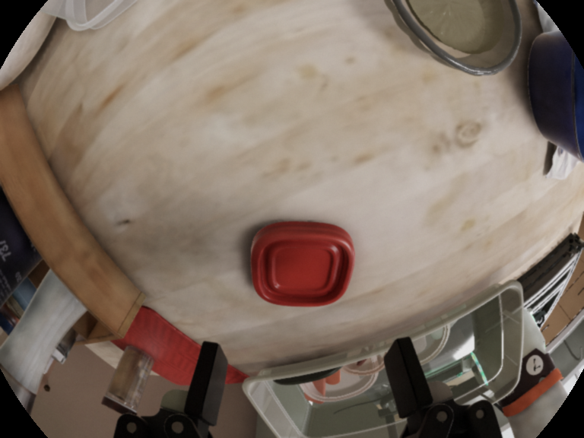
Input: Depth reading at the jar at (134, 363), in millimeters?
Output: 209
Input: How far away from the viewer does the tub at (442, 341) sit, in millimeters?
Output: 248
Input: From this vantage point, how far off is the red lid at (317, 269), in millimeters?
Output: 147
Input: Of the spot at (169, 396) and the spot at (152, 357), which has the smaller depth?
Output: spot at (169, 396)
